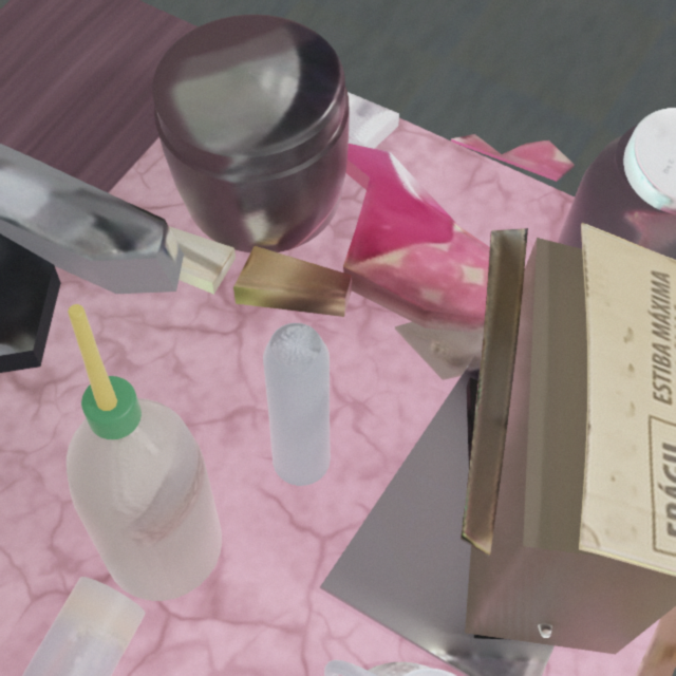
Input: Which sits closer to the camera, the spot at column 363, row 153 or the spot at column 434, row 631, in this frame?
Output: The spot at column 434, row 631
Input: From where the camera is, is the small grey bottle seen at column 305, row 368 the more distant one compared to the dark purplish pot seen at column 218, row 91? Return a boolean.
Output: False
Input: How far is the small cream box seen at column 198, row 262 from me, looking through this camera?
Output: 107.0 centimetres
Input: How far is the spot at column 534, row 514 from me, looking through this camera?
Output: 68.0 centimetres
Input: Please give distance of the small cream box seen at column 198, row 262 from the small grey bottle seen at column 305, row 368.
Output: 31.5 centimetres
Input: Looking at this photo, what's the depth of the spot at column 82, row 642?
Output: 83.4 centimetres
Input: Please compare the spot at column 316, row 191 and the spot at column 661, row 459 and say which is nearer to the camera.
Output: The spot at column 661, row 459
